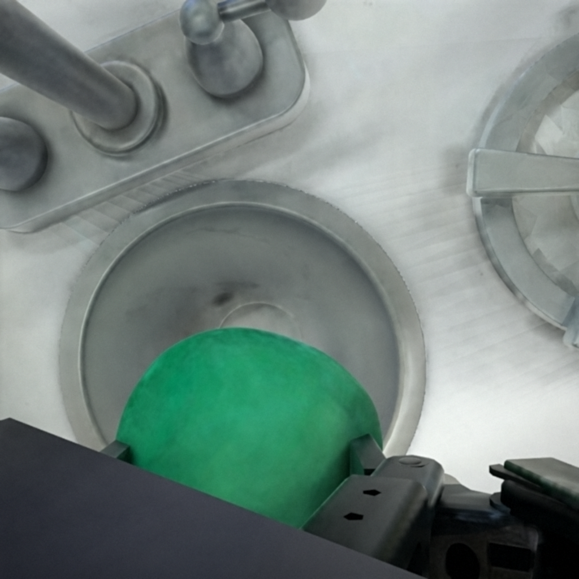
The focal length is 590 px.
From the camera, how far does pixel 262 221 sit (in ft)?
0.921

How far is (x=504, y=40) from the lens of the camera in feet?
0.809

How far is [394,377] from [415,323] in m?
0.029

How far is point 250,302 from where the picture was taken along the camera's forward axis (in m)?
0.326

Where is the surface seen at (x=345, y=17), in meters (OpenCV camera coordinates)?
(0.024, -0.116, 0.253)

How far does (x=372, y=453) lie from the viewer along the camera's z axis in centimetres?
12.5

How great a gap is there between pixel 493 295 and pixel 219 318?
0.147 m

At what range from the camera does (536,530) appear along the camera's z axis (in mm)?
94

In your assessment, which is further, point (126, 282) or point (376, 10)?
point (126, 282)

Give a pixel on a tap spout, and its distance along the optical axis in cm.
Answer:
[23, 39], 15.6 cm

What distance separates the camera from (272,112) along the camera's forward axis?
24.2 centimetres

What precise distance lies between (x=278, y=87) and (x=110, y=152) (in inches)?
2.93

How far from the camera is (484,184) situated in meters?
0.225

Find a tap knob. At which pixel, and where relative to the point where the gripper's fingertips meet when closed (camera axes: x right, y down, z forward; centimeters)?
(220,49), offset (-1.4, -13.1, 5.6)

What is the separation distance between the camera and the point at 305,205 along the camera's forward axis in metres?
0.256

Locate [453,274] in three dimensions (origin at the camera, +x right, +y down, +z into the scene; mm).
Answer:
(71, -6, 254)

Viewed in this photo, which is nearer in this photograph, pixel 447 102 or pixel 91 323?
pixel 447 102

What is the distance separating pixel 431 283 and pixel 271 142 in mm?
93

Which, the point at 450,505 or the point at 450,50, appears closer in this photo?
the point at 450,505
